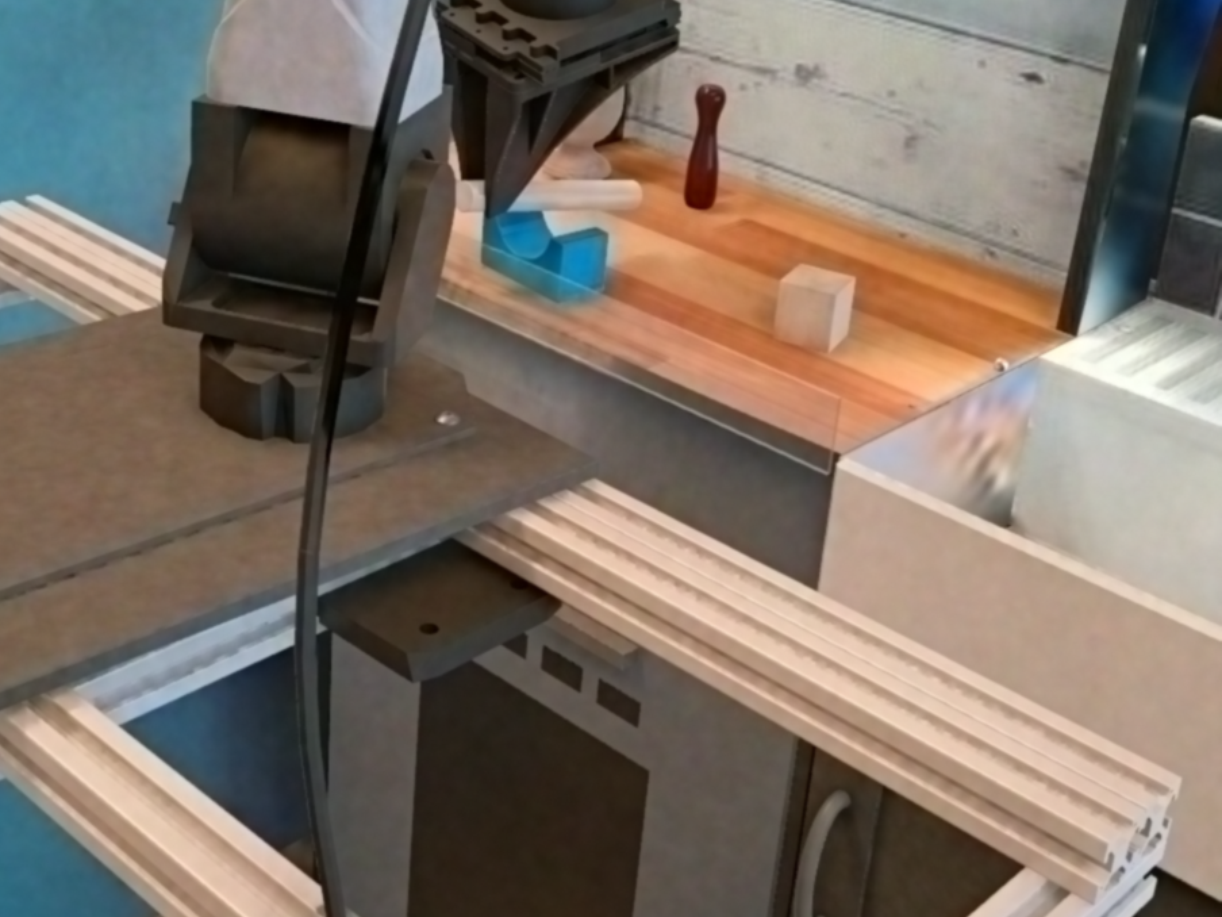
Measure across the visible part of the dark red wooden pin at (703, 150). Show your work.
Real size ≈ 7.1 cm
Opposite edges: (698, 209), (710, 84)
Apparent size = √((710 − 698)² + (209 − 84)²) = 126 px
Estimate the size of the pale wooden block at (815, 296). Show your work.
Real size ≈ 3.9 cm
Opposite edges: (803, 347), (823, 269)
Apparent size = √((823 − 803)² + (347 − 269)²) = 81 px
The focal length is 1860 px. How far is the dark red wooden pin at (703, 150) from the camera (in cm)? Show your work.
Depth = focal length × real size / apparent size = 1860 × 7.1 / 126 = 104.8 cm
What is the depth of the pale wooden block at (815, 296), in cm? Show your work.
Depth = focal length × real size / apparent size = 1860 × 3.9 / 81 = 89.6 cm
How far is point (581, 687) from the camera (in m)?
0.950
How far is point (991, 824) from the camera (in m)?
0.483
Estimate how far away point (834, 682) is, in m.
0.515
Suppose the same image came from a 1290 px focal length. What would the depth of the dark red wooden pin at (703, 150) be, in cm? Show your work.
Depth = focal length × real size / apparent size = 1290 × 7.1 / 126 = 72.7 cm
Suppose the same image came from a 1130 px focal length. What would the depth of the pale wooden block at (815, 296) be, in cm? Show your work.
Depth = focal length × real size / apparent size = 1130 × 3.9 / 81 = 54.4 cm
